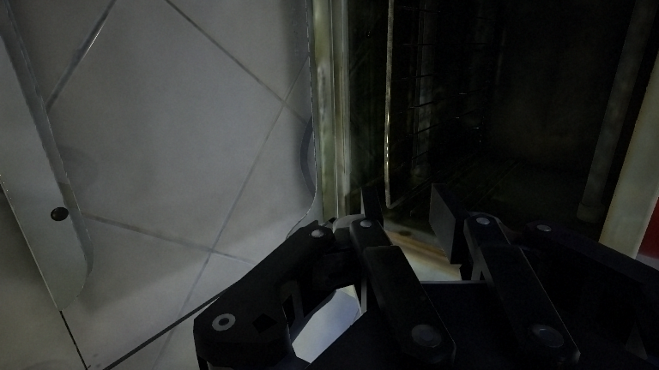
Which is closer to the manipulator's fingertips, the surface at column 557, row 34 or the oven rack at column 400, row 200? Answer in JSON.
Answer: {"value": "oven rack"}
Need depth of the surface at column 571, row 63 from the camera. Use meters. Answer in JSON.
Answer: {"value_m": 0.300}
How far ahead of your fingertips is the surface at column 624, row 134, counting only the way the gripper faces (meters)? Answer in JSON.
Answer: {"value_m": 0.137}
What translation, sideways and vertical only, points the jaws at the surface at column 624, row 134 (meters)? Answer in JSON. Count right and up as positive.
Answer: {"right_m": 0.210, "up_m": 0.001}
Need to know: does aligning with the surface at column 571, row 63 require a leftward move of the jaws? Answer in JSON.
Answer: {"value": false}
